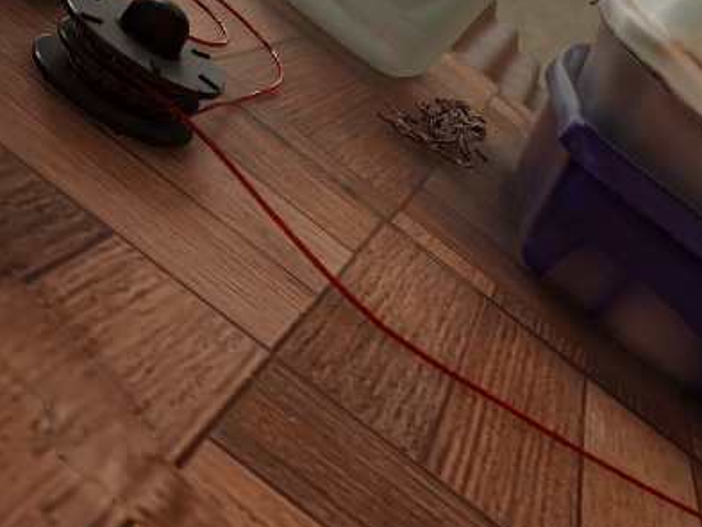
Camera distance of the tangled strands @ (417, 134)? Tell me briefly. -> The depth is 54.4 cm.
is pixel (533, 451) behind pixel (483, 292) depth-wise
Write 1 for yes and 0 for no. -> 0
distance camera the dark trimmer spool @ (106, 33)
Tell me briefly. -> The camera is 32.9 cm from the dark trimmer spool @ (106, 33).
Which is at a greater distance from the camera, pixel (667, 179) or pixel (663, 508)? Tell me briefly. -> Pixel (667, 179) is deeper.
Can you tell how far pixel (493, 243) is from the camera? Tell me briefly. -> Maybe 49.6 cm.
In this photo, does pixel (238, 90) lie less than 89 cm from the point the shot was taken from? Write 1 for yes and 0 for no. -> 1
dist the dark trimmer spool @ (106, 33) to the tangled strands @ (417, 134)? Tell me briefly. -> roughly 23.8 cm
